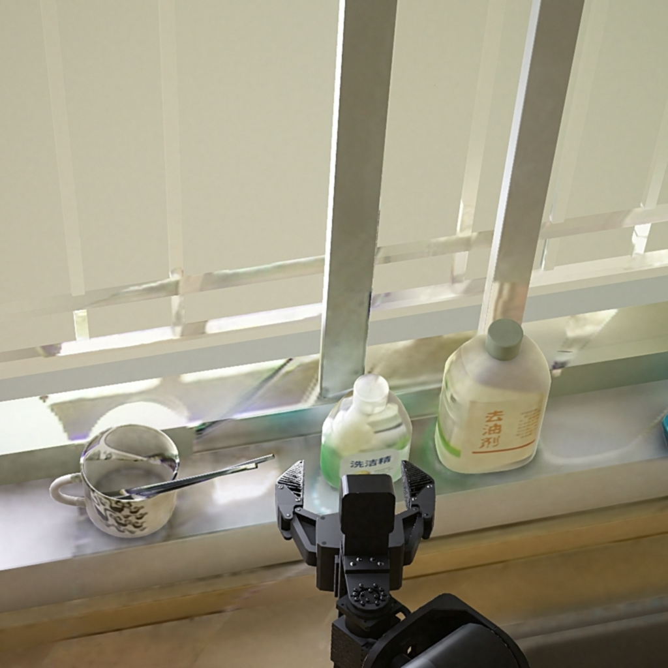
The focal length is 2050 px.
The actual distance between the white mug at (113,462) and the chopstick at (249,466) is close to 0.7 ft.
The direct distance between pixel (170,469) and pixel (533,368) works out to 1.3 ft.
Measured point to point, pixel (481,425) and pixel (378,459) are 0.4 ft apart.
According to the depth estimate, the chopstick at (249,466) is 6.5 ft from the camera.
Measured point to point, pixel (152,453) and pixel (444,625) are 1.5 ft apart.
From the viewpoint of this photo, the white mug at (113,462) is 7.1 ft away.
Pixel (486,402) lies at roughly 6.8 ft from the camera.
